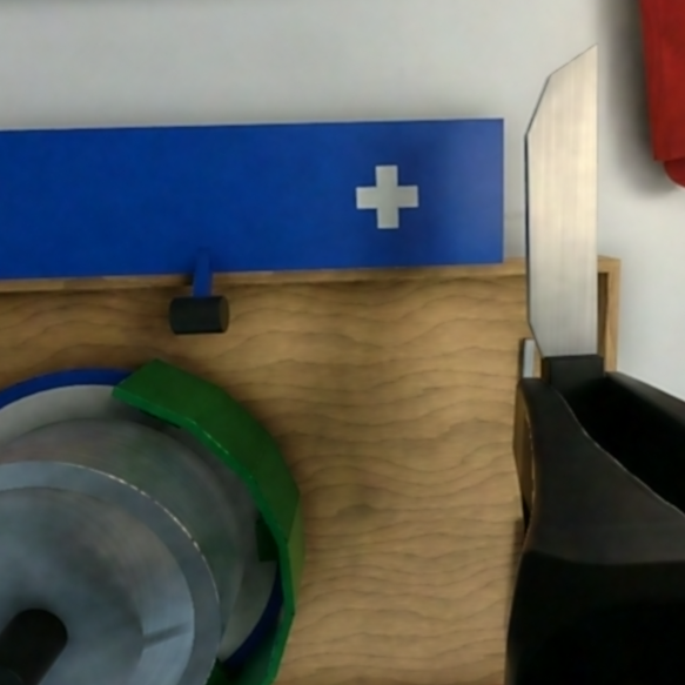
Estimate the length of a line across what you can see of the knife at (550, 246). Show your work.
Physical span ≈ 1.5 cm
Endpoints: (525, 247), (596, 246)
Span in the image = √((596 − 525)² + (247 − 246)²) = 71 px
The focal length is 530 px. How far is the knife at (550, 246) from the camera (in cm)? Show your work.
Depth = focal length × physical span / span in the image = 530 × 1.5 / 71 = 11.2 cm
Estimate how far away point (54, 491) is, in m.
0.140
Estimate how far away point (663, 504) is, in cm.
6.4
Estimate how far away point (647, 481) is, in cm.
9.9
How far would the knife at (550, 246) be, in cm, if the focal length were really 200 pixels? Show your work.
Depth = focal length × physical span / span in the image = 200 × 1.5 / 71 = 4.2 cm
